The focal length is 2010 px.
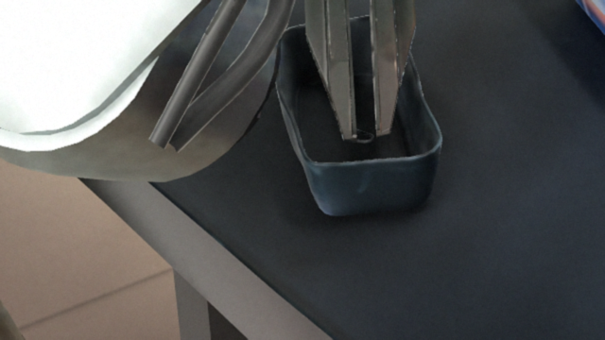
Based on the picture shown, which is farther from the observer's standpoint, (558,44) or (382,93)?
(558,44)

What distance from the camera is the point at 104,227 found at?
207.6cm

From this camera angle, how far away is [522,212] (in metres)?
0.728

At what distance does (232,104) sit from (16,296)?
153.9 centimetres

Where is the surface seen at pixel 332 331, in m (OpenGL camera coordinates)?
(0.010, -0.054, -0.675)

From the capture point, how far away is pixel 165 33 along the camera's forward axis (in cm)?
43.7

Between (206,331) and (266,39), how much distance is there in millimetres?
946

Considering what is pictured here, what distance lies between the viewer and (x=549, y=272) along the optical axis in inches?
27.41

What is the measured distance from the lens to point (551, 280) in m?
0.693

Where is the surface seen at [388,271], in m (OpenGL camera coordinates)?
(0.030, -0.036, -0.702)

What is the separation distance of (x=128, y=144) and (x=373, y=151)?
0.312 metres

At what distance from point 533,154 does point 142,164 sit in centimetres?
31.3

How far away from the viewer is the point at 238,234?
72.5 centimetres

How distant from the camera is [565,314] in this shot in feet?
2.216

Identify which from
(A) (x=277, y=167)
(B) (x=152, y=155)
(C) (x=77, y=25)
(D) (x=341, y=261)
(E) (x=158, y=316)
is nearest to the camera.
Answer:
(C) (x=77, y=25)

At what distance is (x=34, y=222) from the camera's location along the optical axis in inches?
82.30

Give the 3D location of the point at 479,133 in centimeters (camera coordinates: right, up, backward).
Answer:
(6.8, 1.4, -77.4)

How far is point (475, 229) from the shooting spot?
72.1 centimetres

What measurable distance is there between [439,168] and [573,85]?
0.263ft

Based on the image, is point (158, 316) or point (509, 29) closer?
point (509, 29)

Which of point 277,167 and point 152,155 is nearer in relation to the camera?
point 152,155

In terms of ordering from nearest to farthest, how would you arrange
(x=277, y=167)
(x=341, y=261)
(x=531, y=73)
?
(x=341, y=261), (x=277, y=167), (x=531, y=73)

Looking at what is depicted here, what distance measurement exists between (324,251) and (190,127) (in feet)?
0.923
